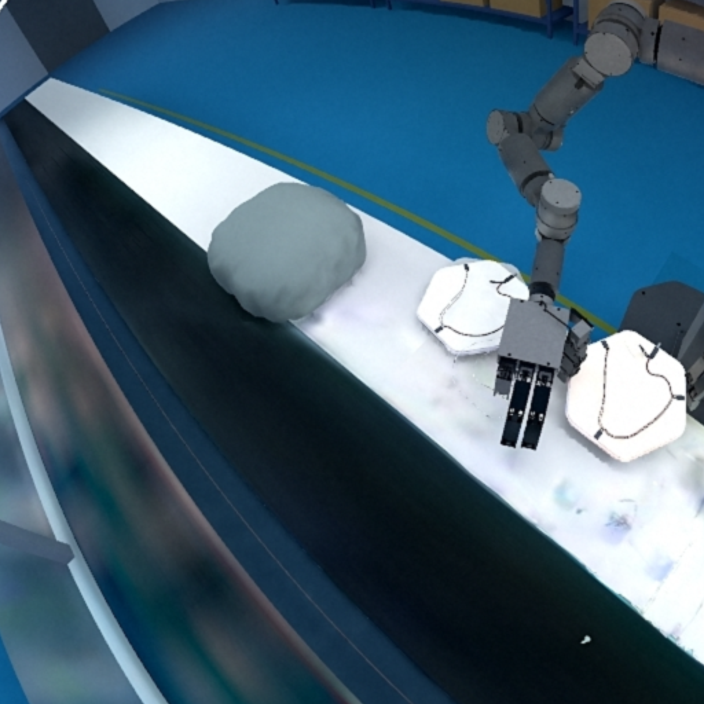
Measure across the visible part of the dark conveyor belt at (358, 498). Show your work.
Actual size ≈ 29.5 cm
Edge pixels: (310, 557), (417, 427)
Apparent size = √((417 − 310)² + (557 − 427)²) = 168 px
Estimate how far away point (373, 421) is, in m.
0.86
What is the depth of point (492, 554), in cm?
68.6
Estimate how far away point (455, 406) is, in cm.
83.4
